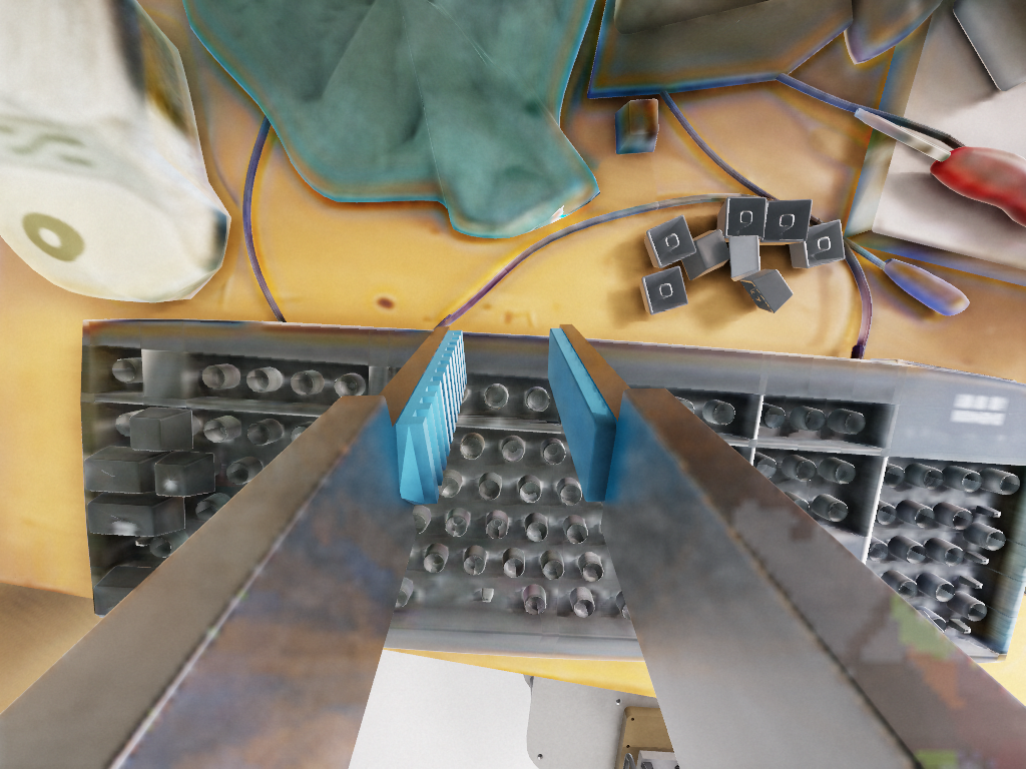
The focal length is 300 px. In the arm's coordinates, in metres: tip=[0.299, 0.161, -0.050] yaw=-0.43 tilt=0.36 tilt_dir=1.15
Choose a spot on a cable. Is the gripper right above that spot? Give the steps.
Cable: at (617, 214)
Where the gripper would land: (506, 353)
Gap right in the picture ≈ 0.054 m
Gap up in the picture ≈ 0.063 m
Picture right, in the arm's axes = (cos(yaw), sin(yaw)) = (cos(-0.43), sin(-0.43)) = (0.909, -0.417)
Picture up, in the arm's axes = (-sin(yaw), cos(yaw)) = (0.417, 0.909)
Move = gap right · picture right + gap up · picture up = 0.054 · (0.909, -0.417) + 0.063 · (0.417, 0.909) = (0.075, 0.035) m
Target = tip + move = (0.299, 0.161) + (0.075, 0.035) = (0.374, 0.196) m
Length of the move = √(0.075² + 0.035²) = 0.083 m
Lined up (within 0.02 m)? 0.083 ≥ 0.02, so no
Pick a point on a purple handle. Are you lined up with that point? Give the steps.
Purple handle: at (898, 271)
Where the gripper would land: (506, 353)
Gap right in the picture ≈ 0.187 m
Gap up in the picture ≈ 0.034 m
Picture right, in the arm's axes = (cos(yaw), sin(yaw)) = (cos(-0.43), sin(-0.43)) = (0.909, -0.417)
Picture up, in the arm's axes = (-sin(yaw), cos(yaw)) = (0.417, 0.909)
Move = gap right · picture right + gap up · picture up = 0.187 · (0.909, -0.417) + 0.034 · (0.417, 0.909) = (0.184, -0.047) m
Target = tip + move = (0.299, 0.161) + (0.184, -0.047) = (0.483, 0.114) m
Length of the move = √(0.184² + (-0.047)²) = 0.190 m
Lined up (within 0.02 m)? 0.190 ≥ 0.02, so no
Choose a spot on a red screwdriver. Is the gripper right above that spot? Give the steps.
Red screwdriver: at (991, 181)
Where the gripper would land: (506, 353)
Gap right in the picture ≈ 0.198 m
Gap up in the picture ≈ 0.064 m
Picture right, in the arm's axes = (cos(yaw), sin(yaw)) = (cos(-0.43), sin(-0.43)) = (0.909, -0.417)
Picture up, in the arm's axes = (-sin(yaw), cos(yaw)) = (0.417, 0.909)
Move = gap right · picture right + gap up · picture up = 0.198 · (0.909, -0.417) + 0.064 · (0.417, 0.909) = (0.207, -0.024) m
Target = tip + move = (0.299, 0.161) + (0.207, -0.024) = (0.506, 0.137) m
Length of the move = √(0.207² + (-0.024)²) = 0.208 m
Lined up (within 0.02 m)? 0.208 ≥ 0.02, so no
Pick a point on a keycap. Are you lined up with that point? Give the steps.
Keycap: at (636, 136)
Where the gripper would land: (506, 353)
Gap right in the picture ≈ 0.060 m
Gap up in the picture ≈ 0.093 m
Picture right, in the arm's axes = (cos(yaw), sin(yaw)) = (cos(-0.43), sin(-0.43)) = (0.909, -0.417)
Picture up, in the arm's axes = (-sin(yaw), cos(yaw)) = (0.417, 0.909)
Move = gap right · picture right + gap up · picture up = 0.060 · (0.909, -0.417) + 0.093 · (0.417, 0.909) = (0.093, 0.060) m
Target = tip + move = (0.299, 0.161) + (0.093, 0.060) = (0.392, 0.221) m
Length of the move = √(0.093² + 0.060²) = 0.111 m
Lined up (within 0.02 m)? 0.111 ≥ 0.02, so no
